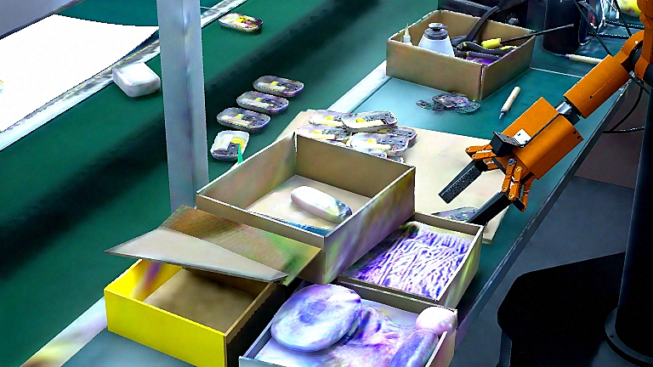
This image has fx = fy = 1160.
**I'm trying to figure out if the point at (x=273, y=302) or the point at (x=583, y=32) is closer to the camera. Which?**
point at (x=273, y=302)

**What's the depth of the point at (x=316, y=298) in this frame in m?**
1.33

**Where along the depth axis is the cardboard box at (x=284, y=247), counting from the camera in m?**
1.34

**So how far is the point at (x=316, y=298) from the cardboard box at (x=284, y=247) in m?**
0.07

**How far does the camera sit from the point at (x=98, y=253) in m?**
1.55

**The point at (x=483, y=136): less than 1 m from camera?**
Nope

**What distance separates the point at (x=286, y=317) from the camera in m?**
1.30

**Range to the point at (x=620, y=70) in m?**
1.53

